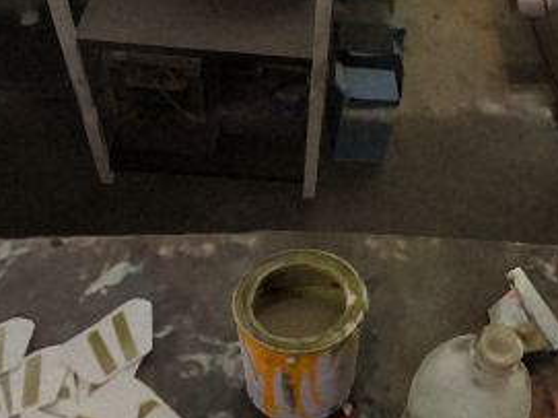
### Range to the scraper at column 556, row 340?
~65.5 centimeters

### Range to the open paint can at column 285, row 309?
~61.9 centimeters

### Range to the point at column 412, row 412?
~46.5 centimeters

### Range to the plastic bottle at column 462, row 402?
~42.0 centimeters

### Range to the point at column 474, row 217?
~190.1 centimeters

### Range to the point at column 423, row 169?
~203.3 centimeters

### closer one? the point at column 330, row 293 / the point at column 151, row 211
the point at column 330, row 293

